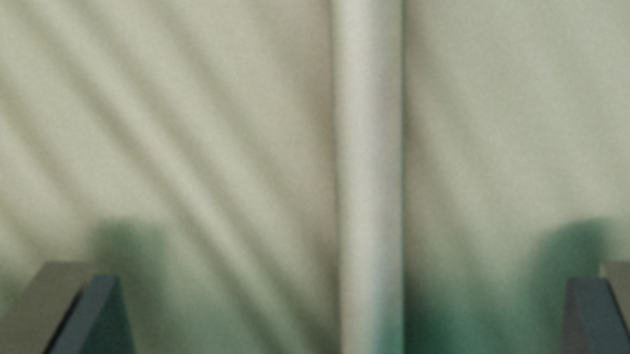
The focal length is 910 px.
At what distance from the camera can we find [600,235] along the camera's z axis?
8.8cm

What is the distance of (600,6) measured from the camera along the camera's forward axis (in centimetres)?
7.8

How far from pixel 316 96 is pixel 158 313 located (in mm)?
29

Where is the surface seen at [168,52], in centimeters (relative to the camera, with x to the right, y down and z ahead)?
(-1.3, -1.1, 8.3)

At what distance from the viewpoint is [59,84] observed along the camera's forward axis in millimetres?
85

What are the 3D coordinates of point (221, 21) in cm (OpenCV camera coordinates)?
(-0.8, -1.4, 8.1)

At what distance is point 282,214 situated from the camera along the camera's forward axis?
8.9 centimetres

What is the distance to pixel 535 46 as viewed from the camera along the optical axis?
0.262ft

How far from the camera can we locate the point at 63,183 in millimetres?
89

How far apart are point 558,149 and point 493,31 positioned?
13mm

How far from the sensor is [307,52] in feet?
0.268

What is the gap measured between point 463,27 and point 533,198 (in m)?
0.019

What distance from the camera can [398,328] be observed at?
0.289 ft

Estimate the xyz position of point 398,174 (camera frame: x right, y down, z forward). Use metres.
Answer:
(0.008, 0.000, 0.081)

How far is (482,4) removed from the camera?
79 mm
